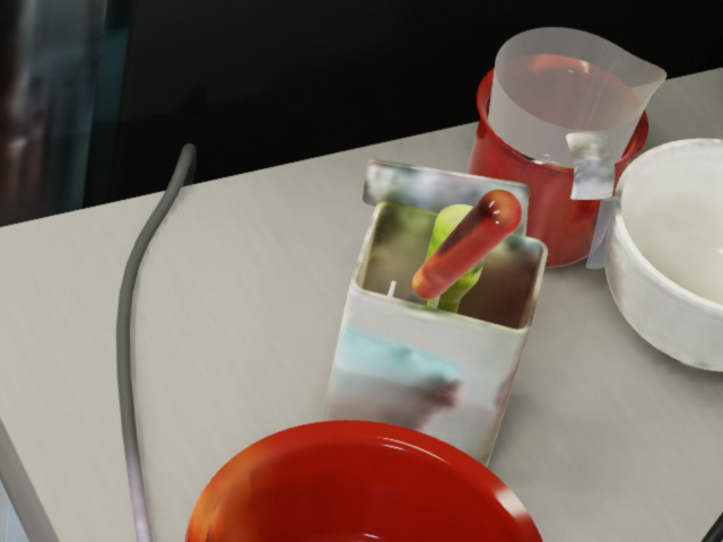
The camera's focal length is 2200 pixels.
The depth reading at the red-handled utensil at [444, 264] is 934 millimeters.
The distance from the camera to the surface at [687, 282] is 1145 millimeters.
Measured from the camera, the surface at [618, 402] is 1090 millimeters away.
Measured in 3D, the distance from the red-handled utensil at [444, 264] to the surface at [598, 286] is 230 millimeters.
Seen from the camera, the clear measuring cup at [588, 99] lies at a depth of 1153 millimeters.
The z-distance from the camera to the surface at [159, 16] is 1156 millimeters.
